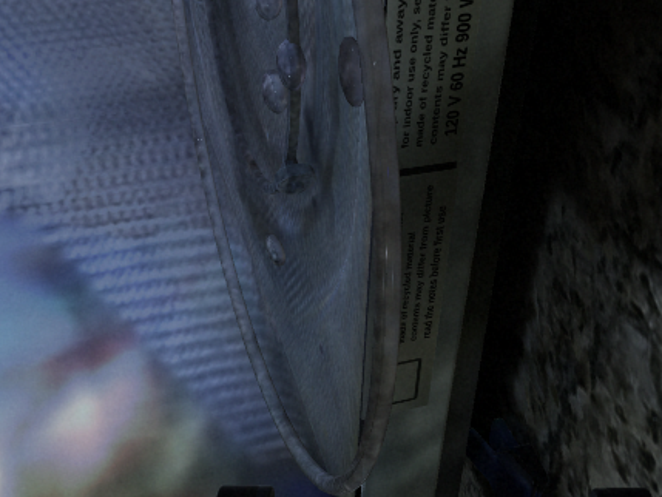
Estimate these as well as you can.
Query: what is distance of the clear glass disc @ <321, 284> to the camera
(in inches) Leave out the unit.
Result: 10.8
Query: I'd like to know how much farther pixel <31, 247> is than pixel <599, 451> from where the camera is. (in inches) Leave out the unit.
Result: 7.3
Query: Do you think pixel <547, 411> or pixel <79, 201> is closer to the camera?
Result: pixel <547, 411>
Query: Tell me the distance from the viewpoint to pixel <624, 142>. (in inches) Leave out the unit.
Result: 8.7
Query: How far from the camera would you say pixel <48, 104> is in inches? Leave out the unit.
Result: 20.2
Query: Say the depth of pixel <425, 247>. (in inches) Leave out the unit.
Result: 9.4
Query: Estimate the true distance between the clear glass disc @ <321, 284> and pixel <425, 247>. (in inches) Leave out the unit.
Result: 1.8
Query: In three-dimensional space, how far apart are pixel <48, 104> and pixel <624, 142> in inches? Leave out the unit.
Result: 14.6
